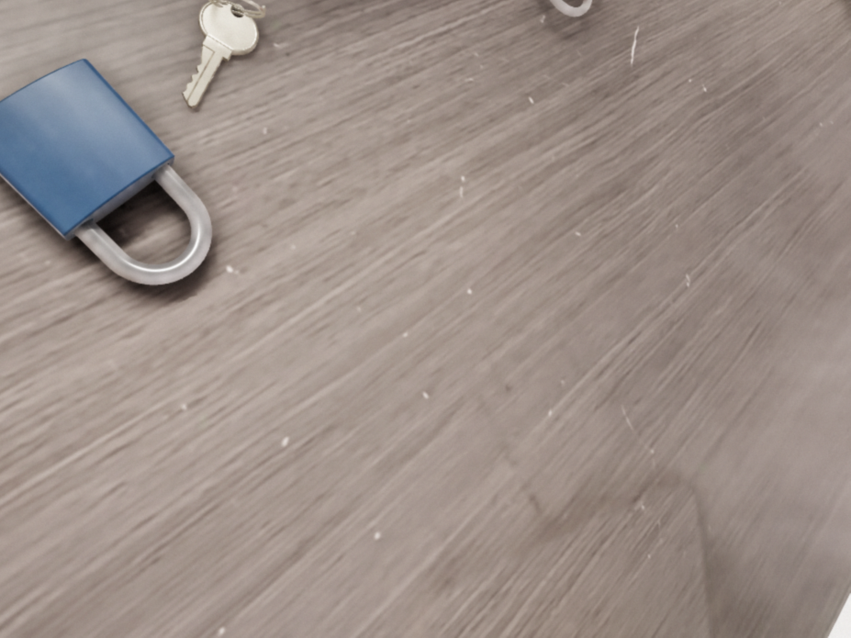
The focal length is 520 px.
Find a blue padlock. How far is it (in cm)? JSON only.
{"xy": [60, 164], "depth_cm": 13.4}
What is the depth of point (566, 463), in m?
0.21
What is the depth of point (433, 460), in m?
0.19
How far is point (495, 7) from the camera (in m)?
0.23
